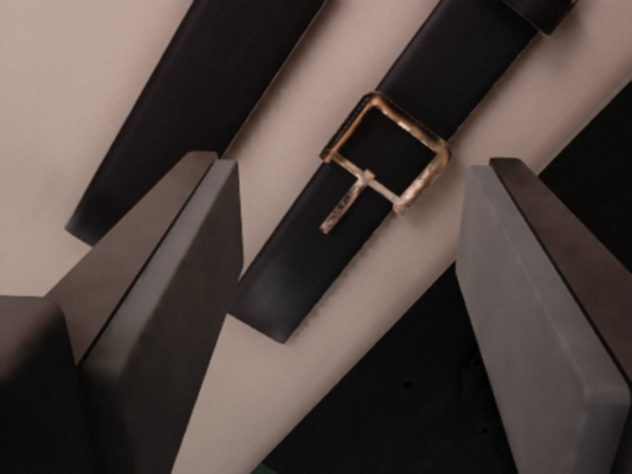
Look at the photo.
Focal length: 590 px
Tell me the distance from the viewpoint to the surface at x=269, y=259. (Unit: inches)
5.7 in

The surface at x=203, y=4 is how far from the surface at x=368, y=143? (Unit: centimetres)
4.5 cm

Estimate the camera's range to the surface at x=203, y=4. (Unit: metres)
0.120 m

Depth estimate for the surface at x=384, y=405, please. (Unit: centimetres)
63.0 cm

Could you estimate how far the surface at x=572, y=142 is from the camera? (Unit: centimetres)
49.9 cm

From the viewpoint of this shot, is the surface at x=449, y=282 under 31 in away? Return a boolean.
True

